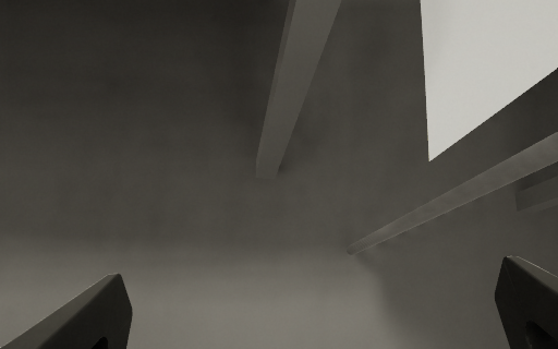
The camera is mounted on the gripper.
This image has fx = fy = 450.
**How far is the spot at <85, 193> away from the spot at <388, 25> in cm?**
77.9 cm

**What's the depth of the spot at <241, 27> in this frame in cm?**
103.1 cm

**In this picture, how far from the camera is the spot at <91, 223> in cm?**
86.5 cm

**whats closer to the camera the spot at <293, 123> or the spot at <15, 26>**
the spot at <293, 123>

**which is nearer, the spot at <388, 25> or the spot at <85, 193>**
the spot at <85, 193>

